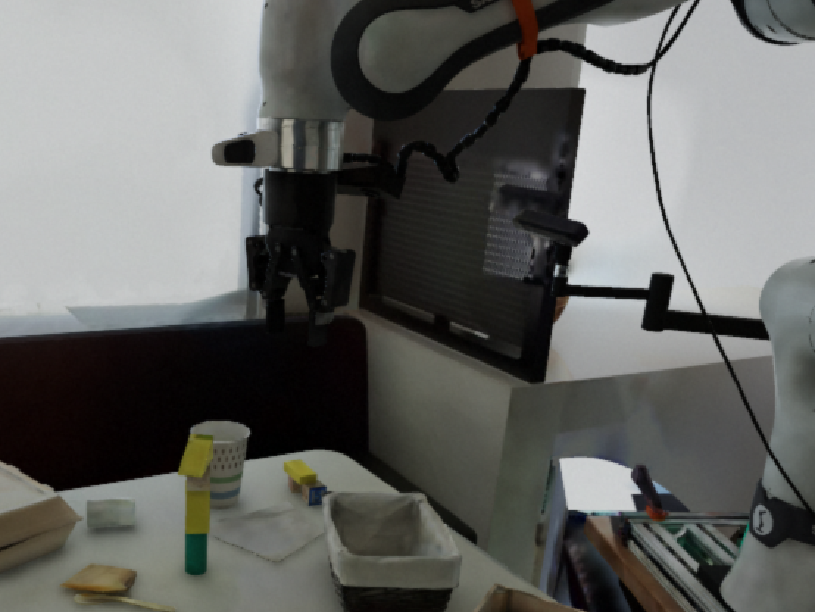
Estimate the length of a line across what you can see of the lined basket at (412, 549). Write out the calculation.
Real span ≈ 15.9 cm
Opposite edges: (328, 556), (461, 556)
Span in pixels = 461 - 328 = 133 px
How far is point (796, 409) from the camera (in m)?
0.82
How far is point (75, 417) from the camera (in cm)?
171.5
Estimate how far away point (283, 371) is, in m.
1.93
